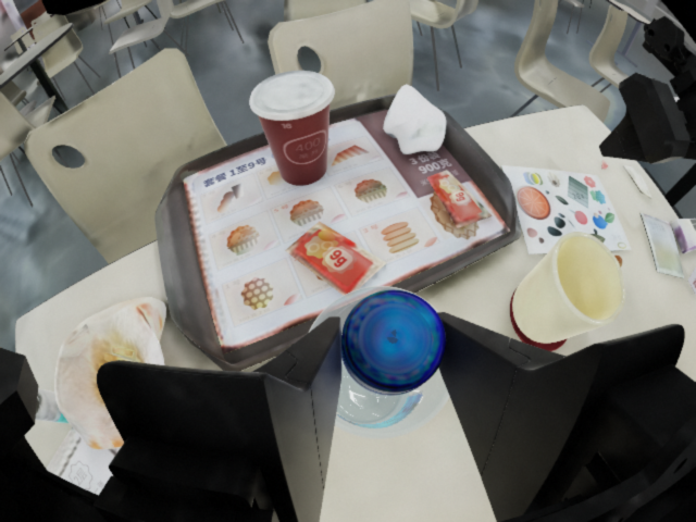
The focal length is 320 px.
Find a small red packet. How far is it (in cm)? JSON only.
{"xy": [345, 257], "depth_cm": 33.6}
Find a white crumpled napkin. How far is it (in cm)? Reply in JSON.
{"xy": [414, 113], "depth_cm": 40.6}
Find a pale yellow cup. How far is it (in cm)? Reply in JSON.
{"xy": [588, 291], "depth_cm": 27.2}
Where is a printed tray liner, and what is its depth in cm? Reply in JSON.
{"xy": [356, 190], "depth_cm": 38.5}
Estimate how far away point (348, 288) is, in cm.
32.6
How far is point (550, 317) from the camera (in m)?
0.244
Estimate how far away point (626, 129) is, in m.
0.174
